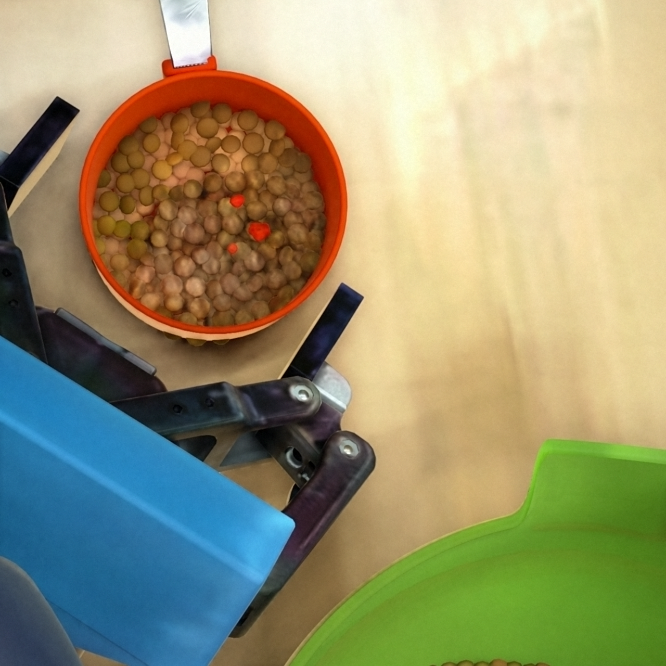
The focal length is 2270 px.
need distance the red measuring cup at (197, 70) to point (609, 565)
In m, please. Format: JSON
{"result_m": 0.176}

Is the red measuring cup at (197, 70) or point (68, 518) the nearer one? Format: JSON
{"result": "point (68, 518)"}

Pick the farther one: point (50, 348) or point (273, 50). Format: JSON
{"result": "point (273, 50)"}

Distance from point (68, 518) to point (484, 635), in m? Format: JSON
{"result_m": 0.206}

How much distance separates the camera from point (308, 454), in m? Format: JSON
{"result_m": 0.595}

